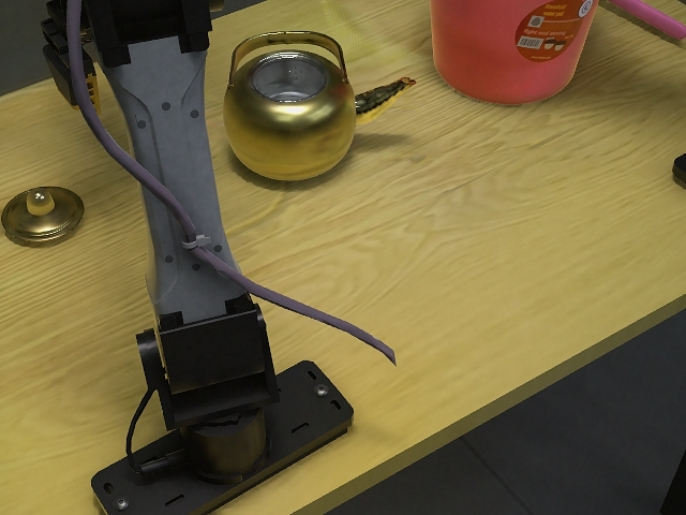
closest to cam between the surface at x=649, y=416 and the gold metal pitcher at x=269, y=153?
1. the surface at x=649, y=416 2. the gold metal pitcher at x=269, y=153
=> 2. the gold metal pitcher at x=269, y=153
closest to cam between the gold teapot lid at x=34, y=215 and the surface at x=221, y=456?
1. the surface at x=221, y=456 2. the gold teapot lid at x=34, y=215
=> 1. the surface at x=221, y=456
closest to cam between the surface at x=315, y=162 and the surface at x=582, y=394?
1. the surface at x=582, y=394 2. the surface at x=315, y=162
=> 2. the surface at x=315, y=162
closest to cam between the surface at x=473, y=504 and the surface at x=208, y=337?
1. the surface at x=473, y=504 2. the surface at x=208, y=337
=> 2. the surface at x=208, y=337
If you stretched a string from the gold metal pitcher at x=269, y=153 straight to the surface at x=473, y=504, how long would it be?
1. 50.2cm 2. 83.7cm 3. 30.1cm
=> 2. 83.7cm
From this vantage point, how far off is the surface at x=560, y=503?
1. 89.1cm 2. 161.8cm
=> 2. 161.8cm
